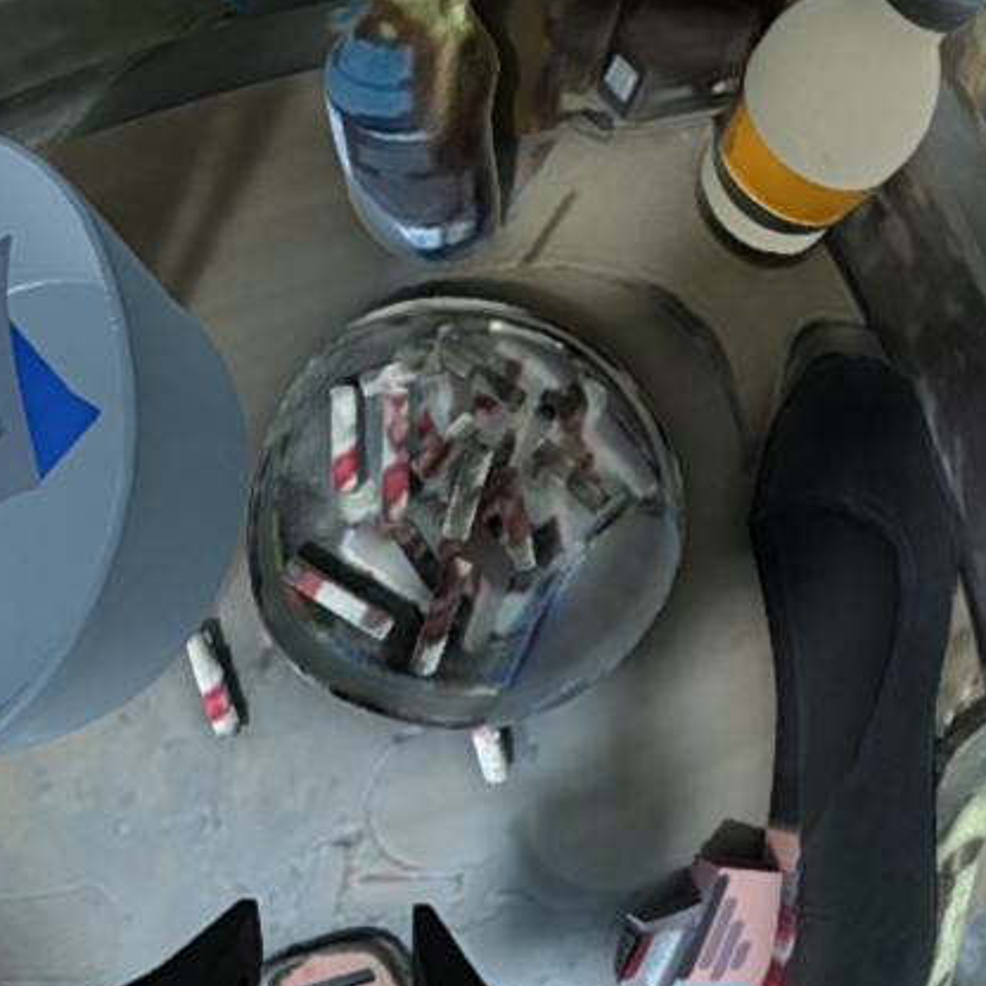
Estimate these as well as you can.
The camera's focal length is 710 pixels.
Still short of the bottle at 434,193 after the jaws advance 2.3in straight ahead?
Yes.
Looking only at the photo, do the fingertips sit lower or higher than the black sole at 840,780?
Lower.
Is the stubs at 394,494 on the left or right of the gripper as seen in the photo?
Right.
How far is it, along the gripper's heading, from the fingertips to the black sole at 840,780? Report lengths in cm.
5.2cm.
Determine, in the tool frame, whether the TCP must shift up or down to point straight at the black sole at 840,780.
Down.
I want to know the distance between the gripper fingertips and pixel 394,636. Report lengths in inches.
3.4in.
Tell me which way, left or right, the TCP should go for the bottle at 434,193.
Right.
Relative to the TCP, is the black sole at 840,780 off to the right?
Yes.
